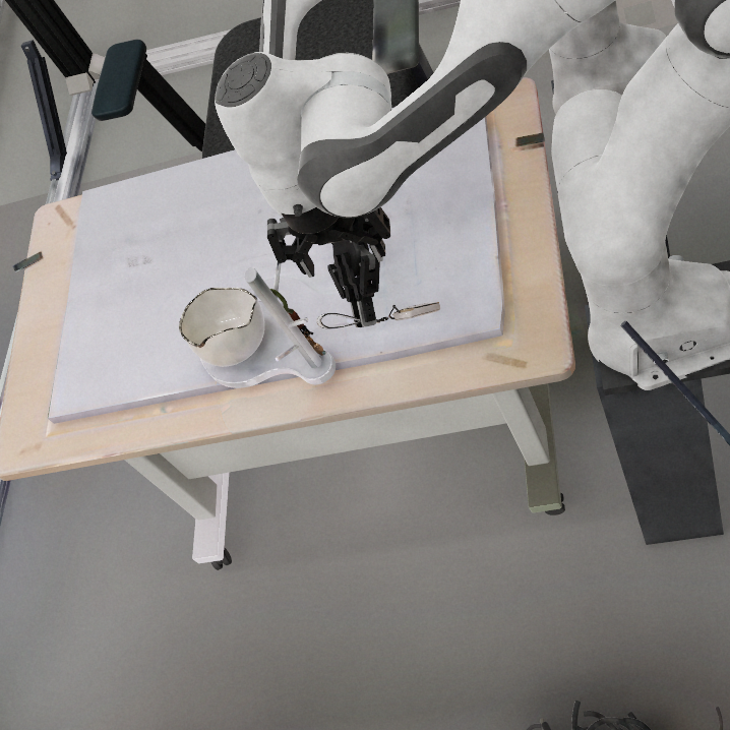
Question: From the camera's viewpoint, is the point at (172,225) closer in than the point at (651,436)?
Answer: no

Question: I need to know: is the cream bowl at (216,325) over 0.9 m from the camera?
Answer: yes

Question: Can you tell how far the point at (369,77) is from the camera? A rough figure will do.
Answer: The camera is 1.1 m from the point at (369,77).

Question: What's the z-distance of the point at (668,187) from the camera? A rough figure will do.
Answer: I'd say 1.2 m.

